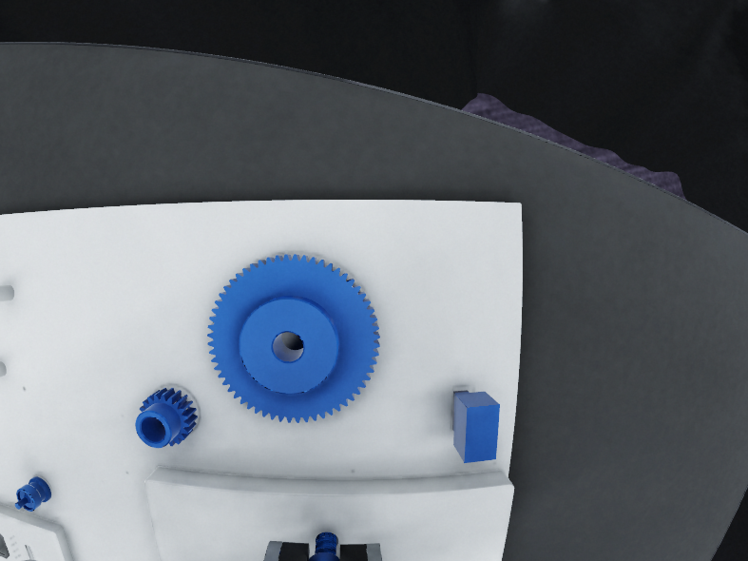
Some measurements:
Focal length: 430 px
To grasp the blue gear at 161,412, the jaws have to slide left.
For a straight-on approach to the large blue disc gear at 278,286, shift the end effector 2 centimeters to the left and 10 centimeters up.
The along-axis distance from the fingertips to the small blue connector at 28,493 works out to 1 centimeter.
